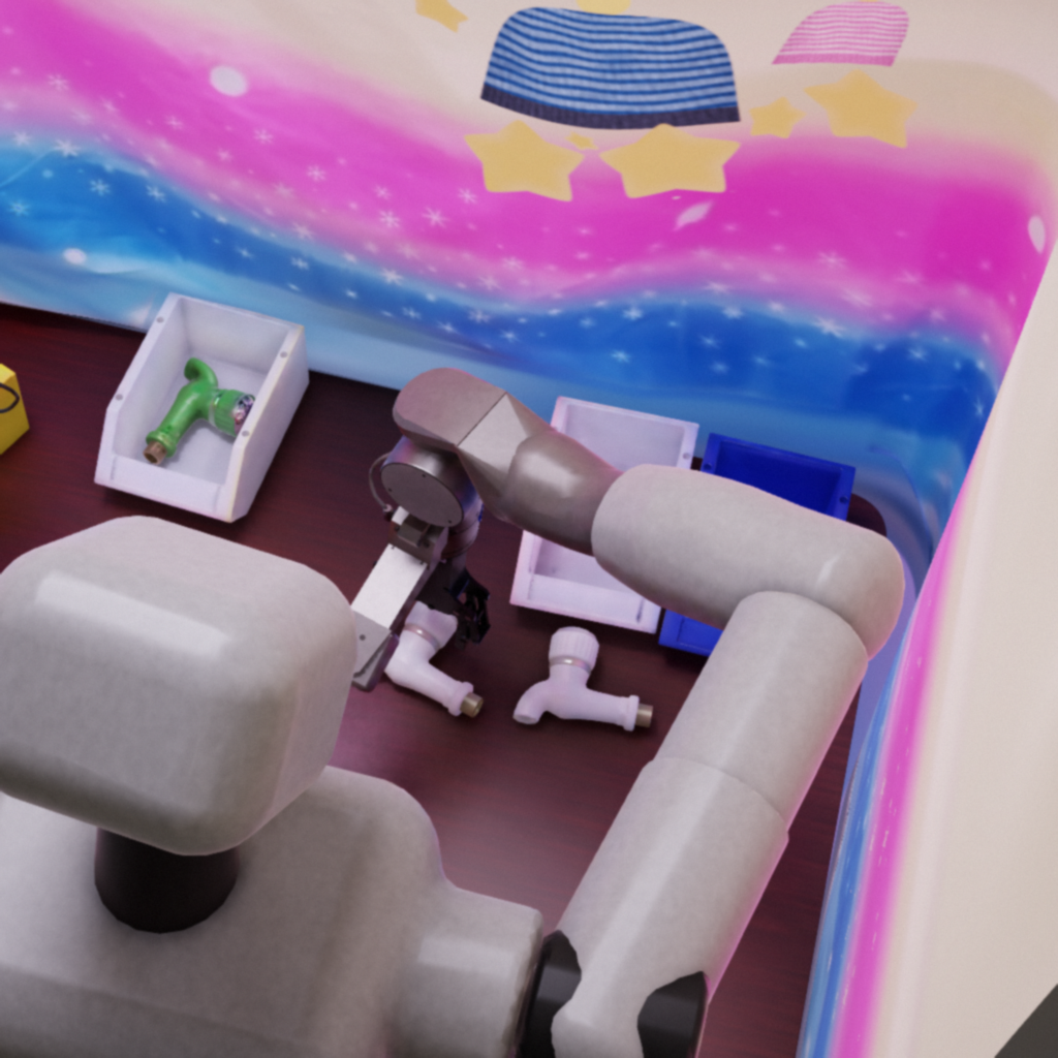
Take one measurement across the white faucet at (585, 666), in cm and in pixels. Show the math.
True size ≈ 7.1 cm
Opposite edges: (582, 718), (588, 631)
Size in the image = √((588 − 582)² + (718 − 631)²) = 87 px
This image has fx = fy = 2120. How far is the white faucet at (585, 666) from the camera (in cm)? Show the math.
Distance = focal length × true size ÷ size in the image = 2120 × 7.1 ÷ 87 = 173.0 cm
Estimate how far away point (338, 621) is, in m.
0.975
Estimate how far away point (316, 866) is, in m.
1.078
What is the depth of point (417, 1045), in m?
1.076
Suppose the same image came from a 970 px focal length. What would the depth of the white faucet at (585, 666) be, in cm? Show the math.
Distance = focal length × true size ÷ size in the image = 970 × 7.1 ÷ 87 = 79.2 cm
